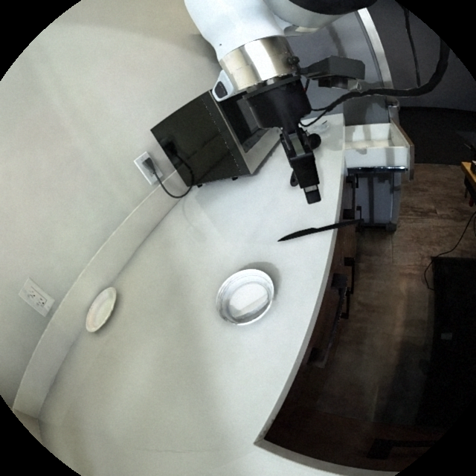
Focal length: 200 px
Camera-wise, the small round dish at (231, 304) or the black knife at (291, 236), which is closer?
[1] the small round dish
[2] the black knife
[1] the small round dish
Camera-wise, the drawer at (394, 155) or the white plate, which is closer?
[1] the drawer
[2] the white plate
[2] the white plate
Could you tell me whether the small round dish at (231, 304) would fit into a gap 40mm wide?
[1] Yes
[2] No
[2] No
